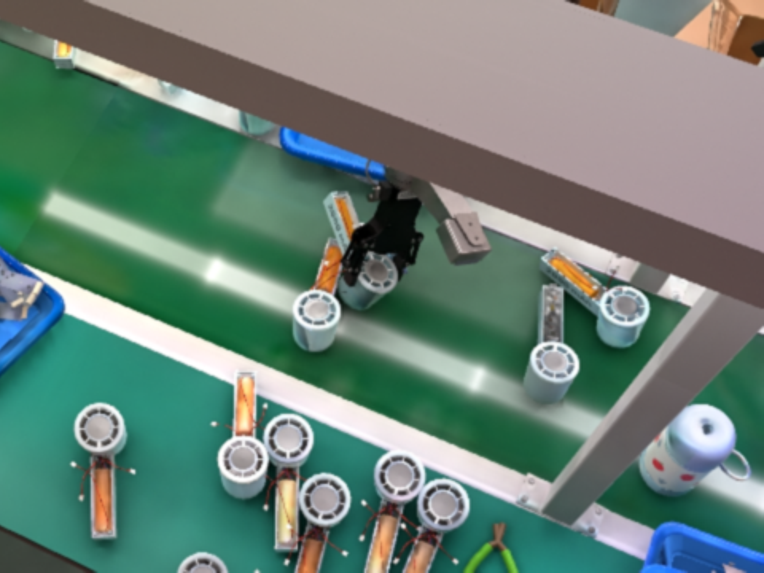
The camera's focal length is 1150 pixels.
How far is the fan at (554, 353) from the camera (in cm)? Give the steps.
Physical size ~ 12.8 cm
Endpoints: (546, 404), (563, 306)
Size in the image = sqrt((563 - 546)**2 + (404 - 306)**2) = 99 px
Depth = focal length * physical size / size in the image = 1150 * 12.8 / 99 = 148.7 cm
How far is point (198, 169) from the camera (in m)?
1.571
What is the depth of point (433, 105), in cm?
49.6
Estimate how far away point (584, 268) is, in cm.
149.7
